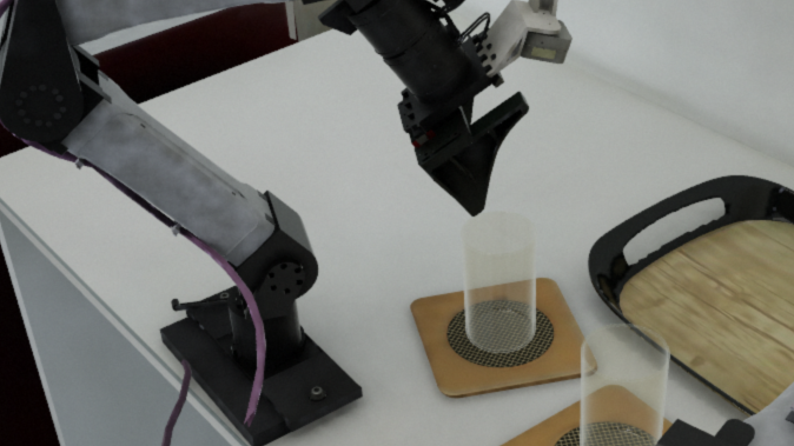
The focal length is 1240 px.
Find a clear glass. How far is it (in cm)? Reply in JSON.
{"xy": [497, 272], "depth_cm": 110.1}
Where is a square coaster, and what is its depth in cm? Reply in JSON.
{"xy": [454, 378], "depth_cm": 113.4}
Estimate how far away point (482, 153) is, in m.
1.036
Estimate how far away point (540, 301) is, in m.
1.219
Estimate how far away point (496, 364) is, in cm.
114.7
